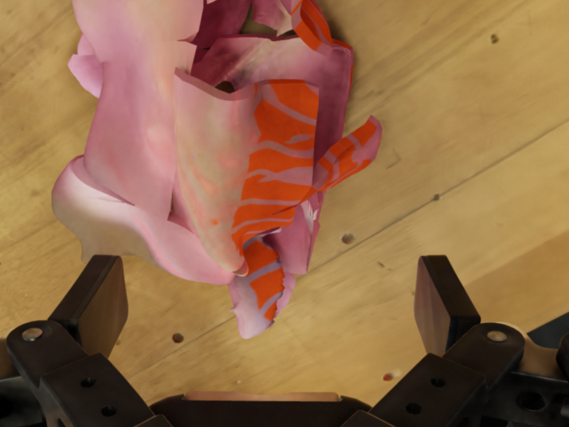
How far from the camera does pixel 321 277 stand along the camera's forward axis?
0.459 metres

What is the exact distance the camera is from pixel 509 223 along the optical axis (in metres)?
0.440

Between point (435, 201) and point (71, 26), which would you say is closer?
point (71, 26)

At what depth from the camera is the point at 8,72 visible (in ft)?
1.306

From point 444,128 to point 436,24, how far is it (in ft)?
0.228

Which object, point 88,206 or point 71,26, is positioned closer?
point 88,206

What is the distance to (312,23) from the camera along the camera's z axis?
0.988ft

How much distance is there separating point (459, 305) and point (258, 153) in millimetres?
149

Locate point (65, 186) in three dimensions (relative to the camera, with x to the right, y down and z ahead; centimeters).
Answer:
(-12.4, -1.5, 34.1)

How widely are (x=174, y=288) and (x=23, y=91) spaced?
0.581 feet

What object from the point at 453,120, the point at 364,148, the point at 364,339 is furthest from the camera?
the point at 364,339

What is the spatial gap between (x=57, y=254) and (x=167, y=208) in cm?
17.0

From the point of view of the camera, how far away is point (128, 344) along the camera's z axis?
485mm

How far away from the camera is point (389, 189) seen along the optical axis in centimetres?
43.0

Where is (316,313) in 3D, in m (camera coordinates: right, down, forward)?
(0.025, 0.078, 0.472)

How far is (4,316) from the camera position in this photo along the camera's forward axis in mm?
474

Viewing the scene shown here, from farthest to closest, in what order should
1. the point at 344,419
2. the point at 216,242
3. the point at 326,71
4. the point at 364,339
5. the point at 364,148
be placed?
the point at 364,339 > the point at 326,71 > the point at 364,148 > the point at 216,242 > the point at 344,419

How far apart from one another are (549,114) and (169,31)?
26.5cm

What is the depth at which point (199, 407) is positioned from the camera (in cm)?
11.0

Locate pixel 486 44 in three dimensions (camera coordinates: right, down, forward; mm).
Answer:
(131, -110, 390)

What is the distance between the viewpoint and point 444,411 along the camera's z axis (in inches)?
3.98

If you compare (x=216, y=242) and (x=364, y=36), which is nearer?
(x=216, y=242)

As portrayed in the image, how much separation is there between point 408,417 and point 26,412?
0.082 m
